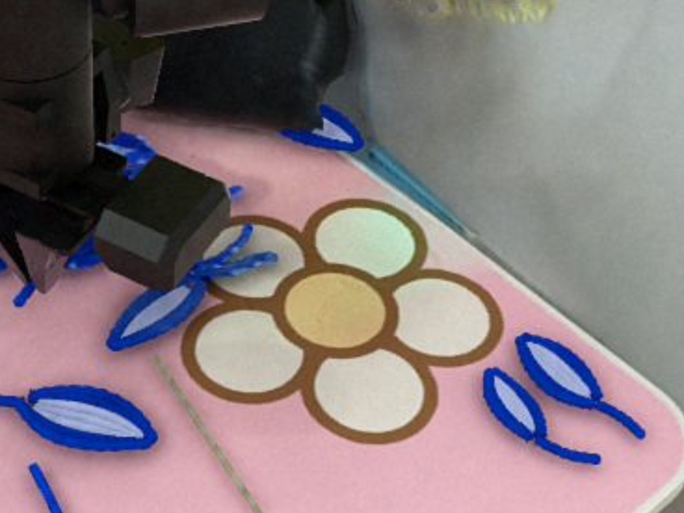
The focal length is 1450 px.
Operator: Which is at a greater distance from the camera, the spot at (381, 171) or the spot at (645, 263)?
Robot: the spot at (381, 171)
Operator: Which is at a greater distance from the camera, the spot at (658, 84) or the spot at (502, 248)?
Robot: the spot at (502, 248)
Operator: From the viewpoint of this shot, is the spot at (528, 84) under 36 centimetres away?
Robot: no
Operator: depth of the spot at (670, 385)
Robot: around 79.3 centimetres
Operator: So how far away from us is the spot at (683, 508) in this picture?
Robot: around 82.2 centimetres
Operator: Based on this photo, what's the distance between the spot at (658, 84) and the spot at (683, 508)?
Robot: around 25.2 centimetres
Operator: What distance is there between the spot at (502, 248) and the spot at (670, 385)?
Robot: around 14.1 centimetres
